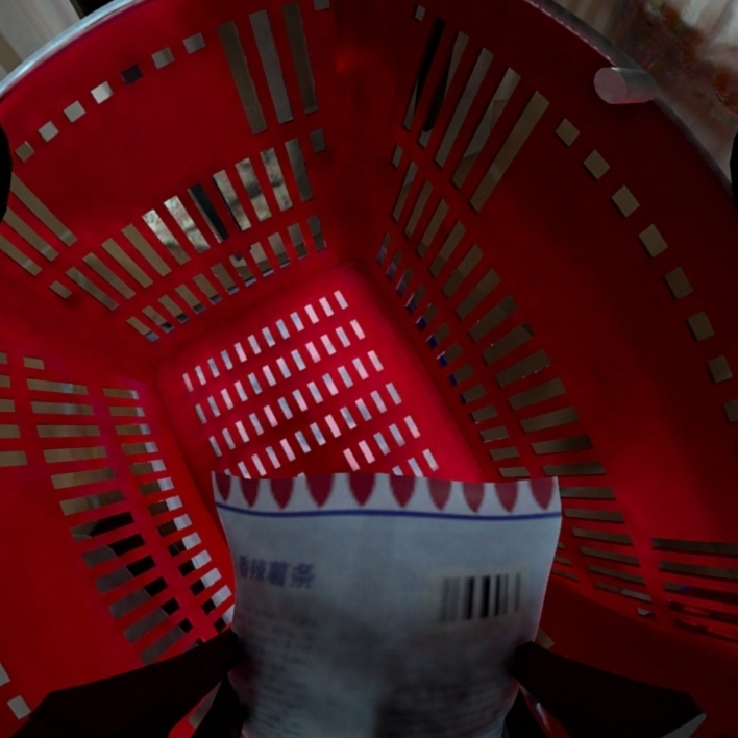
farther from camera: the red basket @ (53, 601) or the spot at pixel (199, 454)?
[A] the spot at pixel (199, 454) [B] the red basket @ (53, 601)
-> A
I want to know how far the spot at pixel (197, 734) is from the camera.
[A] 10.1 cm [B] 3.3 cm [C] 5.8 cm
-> C
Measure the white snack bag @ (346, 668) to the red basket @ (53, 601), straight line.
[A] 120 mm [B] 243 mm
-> A
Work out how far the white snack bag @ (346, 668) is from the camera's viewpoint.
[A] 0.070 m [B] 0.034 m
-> A
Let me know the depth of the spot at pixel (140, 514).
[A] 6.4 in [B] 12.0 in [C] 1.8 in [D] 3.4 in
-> A
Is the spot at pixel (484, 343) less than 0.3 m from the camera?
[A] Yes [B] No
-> A
